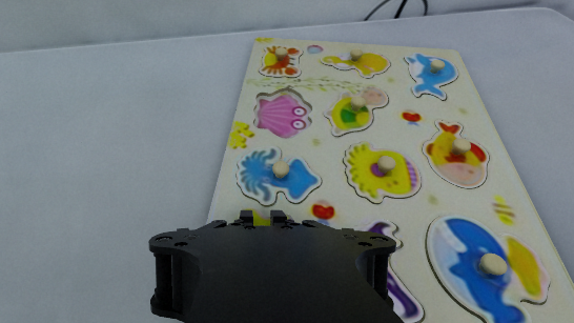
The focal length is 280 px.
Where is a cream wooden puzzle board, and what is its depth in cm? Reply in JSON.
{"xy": [272, 116], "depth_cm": 26.0}
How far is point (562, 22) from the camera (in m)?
0.36
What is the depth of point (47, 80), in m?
0.30
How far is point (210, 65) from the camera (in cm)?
31.2
